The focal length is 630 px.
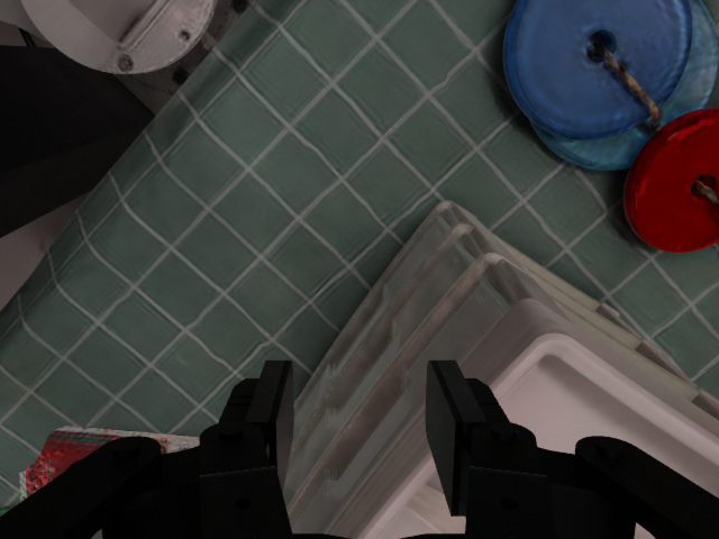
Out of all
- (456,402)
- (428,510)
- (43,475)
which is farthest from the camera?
(43,475)

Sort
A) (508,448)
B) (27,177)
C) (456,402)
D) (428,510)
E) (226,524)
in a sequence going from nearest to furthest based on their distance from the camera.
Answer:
(226,524), (508,448), (456,402), (428,510), (27,177)

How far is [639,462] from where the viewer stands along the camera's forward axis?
11.3cm

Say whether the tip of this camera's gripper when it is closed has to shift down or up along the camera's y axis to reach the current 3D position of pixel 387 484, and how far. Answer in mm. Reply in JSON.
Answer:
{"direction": "down", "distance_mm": 50}

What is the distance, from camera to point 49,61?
2.437 ft

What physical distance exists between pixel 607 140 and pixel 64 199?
0.666m

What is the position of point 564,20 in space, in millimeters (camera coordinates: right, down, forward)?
(117, -143, 362)

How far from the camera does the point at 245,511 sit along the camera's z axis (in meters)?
0.089

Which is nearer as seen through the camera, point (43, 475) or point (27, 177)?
point (43, 475)

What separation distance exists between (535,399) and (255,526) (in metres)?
0.189

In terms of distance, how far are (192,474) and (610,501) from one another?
0.074 meters

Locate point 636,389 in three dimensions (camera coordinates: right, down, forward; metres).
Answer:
(0.093, 0.040, 0.213)

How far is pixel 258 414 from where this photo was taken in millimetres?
131

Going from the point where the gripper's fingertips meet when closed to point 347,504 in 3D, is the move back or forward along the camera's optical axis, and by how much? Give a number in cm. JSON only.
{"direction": "forward", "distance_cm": 11.0}

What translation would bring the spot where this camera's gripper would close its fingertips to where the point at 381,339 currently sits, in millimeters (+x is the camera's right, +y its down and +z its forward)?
(13, 8, 216)

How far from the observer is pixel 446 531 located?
0.797 feet

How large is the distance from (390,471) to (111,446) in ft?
0.511

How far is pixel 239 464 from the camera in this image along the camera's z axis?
11.0 cm

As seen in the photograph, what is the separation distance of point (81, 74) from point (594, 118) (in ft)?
2.202

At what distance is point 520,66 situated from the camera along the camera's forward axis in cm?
36.9

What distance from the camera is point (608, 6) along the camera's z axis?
1.184ft

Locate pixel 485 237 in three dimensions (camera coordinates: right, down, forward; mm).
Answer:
(68, -17, 338)

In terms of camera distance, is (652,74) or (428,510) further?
(652,74)

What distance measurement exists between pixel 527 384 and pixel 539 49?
211 millimetres

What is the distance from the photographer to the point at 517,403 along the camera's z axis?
0.835 feet

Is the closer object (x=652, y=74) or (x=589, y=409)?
(x=589, y=409)

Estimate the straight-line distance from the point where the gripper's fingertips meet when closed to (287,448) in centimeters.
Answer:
2.3
